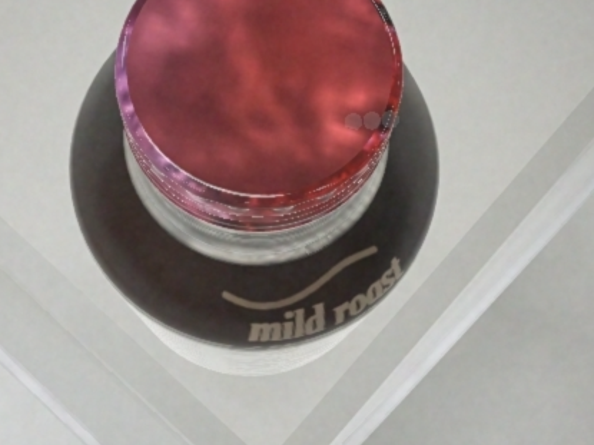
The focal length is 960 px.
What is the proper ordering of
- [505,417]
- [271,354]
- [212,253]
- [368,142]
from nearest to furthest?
[368,142], [212,253], [271,354], [505,417]

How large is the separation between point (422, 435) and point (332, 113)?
14.8cm

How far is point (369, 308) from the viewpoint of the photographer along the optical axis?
16.4cm

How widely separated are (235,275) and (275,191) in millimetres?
33

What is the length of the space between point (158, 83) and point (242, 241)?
30 millimetres

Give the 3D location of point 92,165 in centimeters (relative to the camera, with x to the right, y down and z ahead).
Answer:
(-3.4, -0.9, 15.9)

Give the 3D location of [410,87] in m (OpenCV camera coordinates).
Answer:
(0.019, -0.023, 0.167)

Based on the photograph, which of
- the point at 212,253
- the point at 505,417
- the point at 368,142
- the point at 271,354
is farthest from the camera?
the point at 505,417

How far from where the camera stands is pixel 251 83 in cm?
12.4

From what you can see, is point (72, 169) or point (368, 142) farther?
point (72, 169)

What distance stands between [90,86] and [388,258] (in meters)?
0.059

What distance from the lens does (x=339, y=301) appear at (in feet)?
0.520

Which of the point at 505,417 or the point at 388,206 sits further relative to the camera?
the point at 505,417

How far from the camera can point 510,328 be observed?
259 millimetres

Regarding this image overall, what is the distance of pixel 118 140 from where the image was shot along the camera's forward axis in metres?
0.154

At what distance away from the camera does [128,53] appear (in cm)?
12.4

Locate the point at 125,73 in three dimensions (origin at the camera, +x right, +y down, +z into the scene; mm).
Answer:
(-22, -19, 123)

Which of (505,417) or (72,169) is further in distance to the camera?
(505,417)

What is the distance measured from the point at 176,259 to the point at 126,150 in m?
0.019

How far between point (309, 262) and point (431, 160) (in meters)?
0.031

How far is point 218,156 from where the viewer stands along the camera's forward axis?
122 mm

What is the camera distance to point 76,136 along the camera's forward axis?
0.539 ft

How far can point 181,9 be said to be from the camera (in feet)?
0.412
